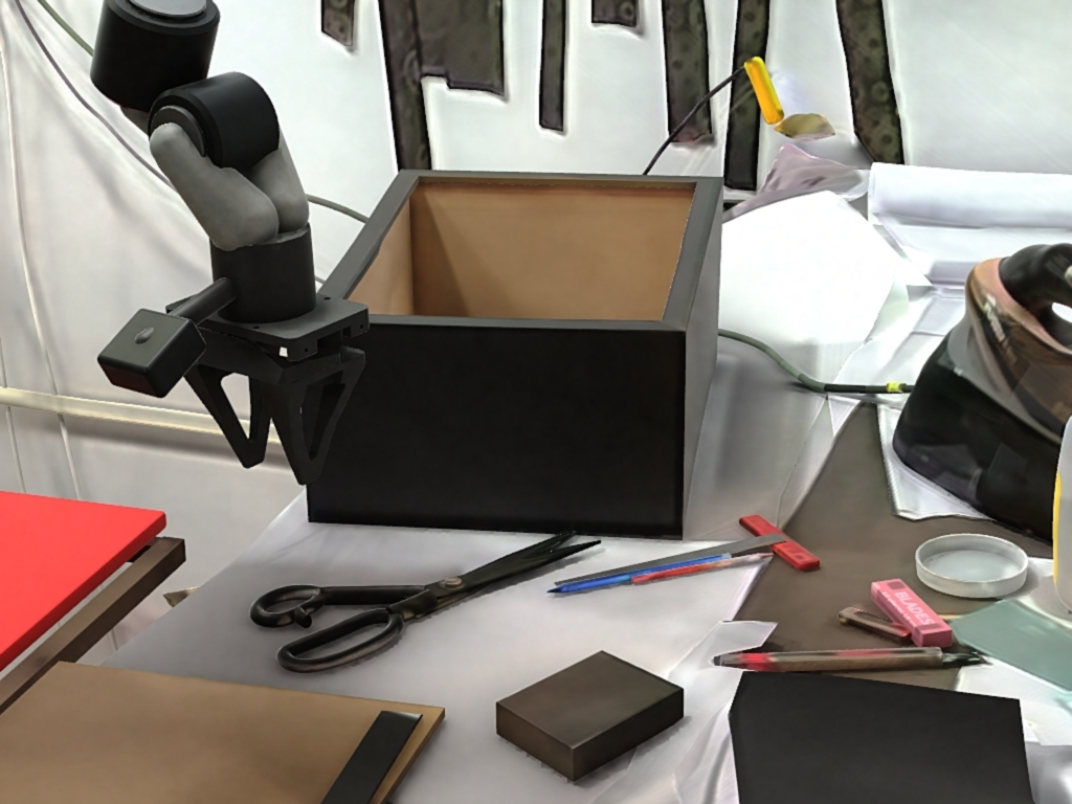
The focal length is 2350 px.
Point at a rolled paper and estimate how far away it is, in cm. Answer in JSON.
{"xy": [1004, 208], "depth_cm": 216.3}
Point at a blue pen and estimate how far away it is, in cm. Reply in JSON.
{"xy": [627, 575], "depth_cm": 154.0}
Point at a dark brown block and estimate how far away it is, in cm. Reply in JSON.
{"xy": [574, 739], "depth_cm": 130.5}
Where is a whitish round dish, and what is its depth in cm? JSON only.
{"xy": [966, 560], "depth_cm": 156.1}
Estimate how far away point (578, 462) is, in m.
1.592
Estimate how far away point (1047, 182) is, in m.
2.166
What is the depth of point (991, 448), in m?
1.633
